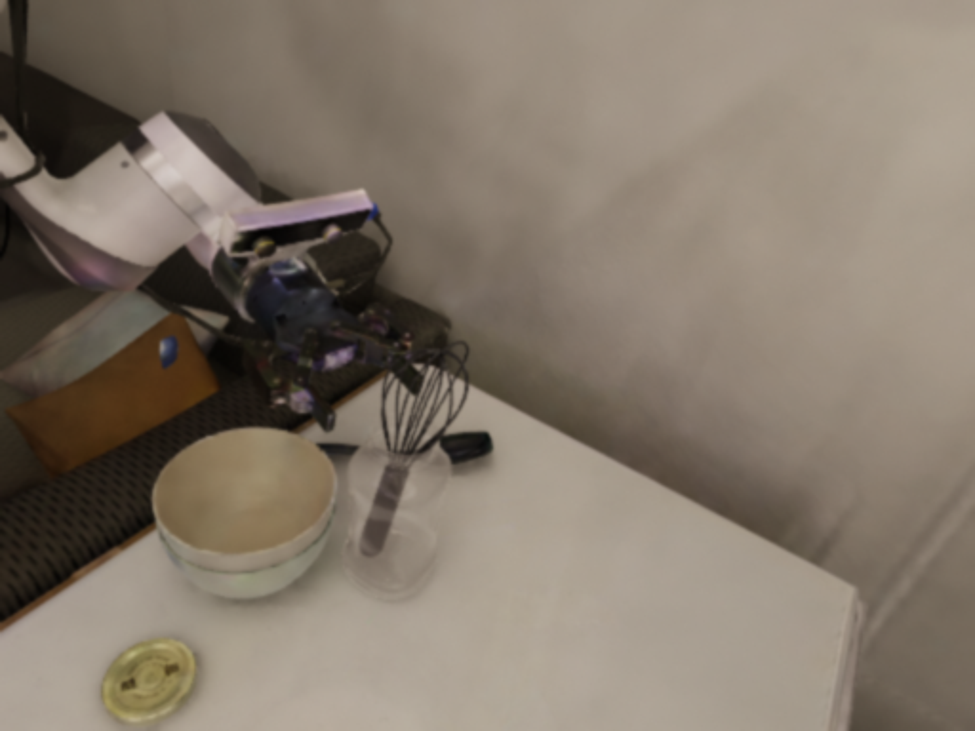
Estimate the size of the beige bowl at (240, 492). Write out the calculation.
Physical size ≈ 14.9 cm
Edge pixels: (152, 499), (334, 499)
Size in pixels = 334 - 152 = 182 px
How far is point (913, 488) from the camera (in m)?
0.828
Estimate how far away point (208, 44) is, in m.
1.181
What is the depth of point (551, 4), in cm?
82.3
